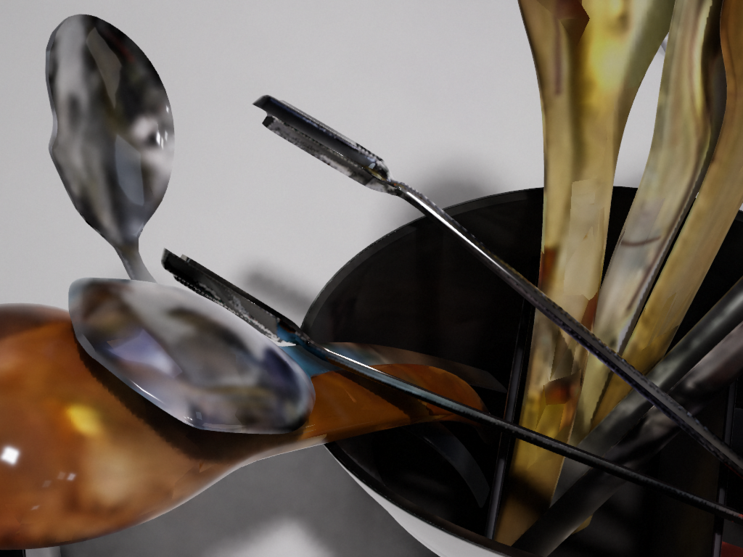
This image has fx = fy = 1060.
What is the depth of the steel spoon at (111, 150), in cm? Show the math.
Actual size ~ 6.1 cm
Opposite edges: (106, 21), (116, 253)
Size in the image = sqrt((116 - 106)**2 + (253 - 21)**2) = 232 px
Depth = focal length * actual size / size in the image = 1060 * 6.1 / 232 = 27.9 cm
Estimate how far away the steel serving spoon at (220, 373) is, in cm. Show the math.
Actual size ~ 6.7 cm
Opposite edges: (68, 296), (308, 417)
Size in the image = sqrt((308 - 68)**2 + (417 - 296)**2) = 269 px
Depth = focal length * actual size / size in the image = 1060 * 6.7 / 269 = 26.4 cm
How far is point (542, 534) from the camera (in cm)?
40.0
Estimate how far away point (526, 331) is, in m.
0.357
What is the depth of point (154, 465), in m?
0.245
